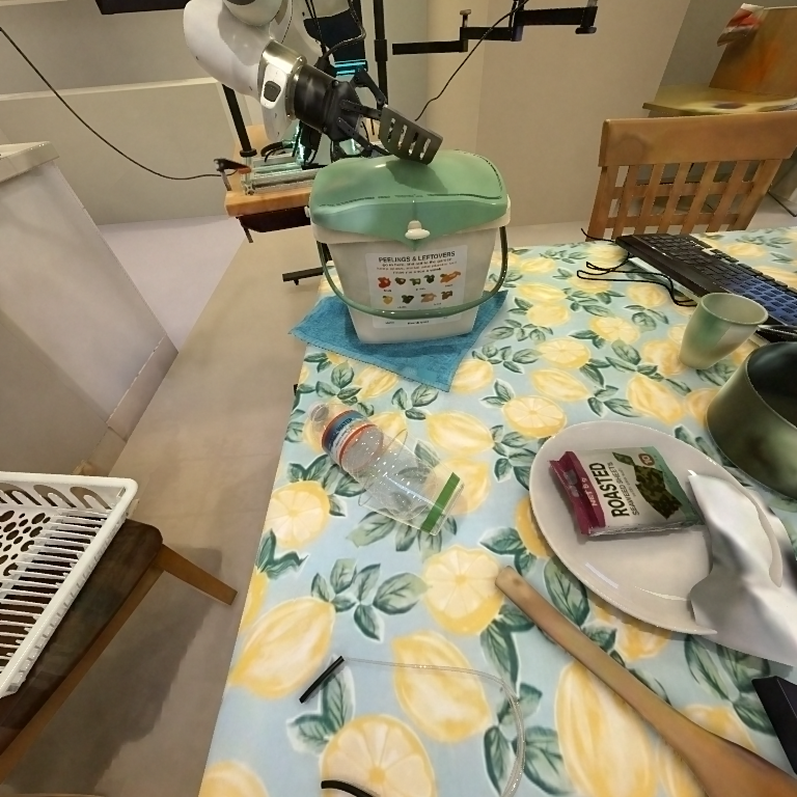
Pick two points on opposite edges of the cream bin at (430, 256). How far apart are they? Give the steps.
Physical size ≈ 25.4 cm
Edges: (403, 158), (418, 341)
Size in pixels = sqrt((418 - 403)^2 + (341 - 158)^2) = 184 px
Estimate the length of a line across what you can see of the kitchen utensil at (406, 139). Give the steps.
Physical size ≈ 6.9 cm
Edges: (379, 123), (434, 155)
Size in pixels = sqrt((434 - 379)^2 + (155 - 123)^2) = 64 px
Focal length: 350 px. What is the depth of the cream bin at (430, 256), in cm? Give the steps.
Distance from the camera = focal length * physical size / size in pixels = 350 * 25.4 / 184 = 48.3 cm
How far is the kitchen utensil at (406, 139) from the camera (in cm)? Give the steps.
Distance from the camera = focal length * physical size / size in pixels = 350 * 6.9 / 64 = 37.7 cm
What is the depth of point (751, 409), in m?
0.371
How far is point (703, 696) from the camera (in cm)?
27.4
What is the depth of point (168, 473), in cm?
133.4
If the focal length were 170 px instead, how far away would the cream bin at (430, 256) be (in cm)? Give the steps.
Distance from the camera = focal length * physical size / size in pixels = 170 * 25.4 / 184 = 23.5 cm
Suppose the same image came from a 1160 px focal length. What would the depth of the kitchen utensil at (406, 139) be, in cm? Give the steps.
Distance from the camera = focal length * physical size / size in pixels = 1160 * 6.9 / 64 = 125.1 cm
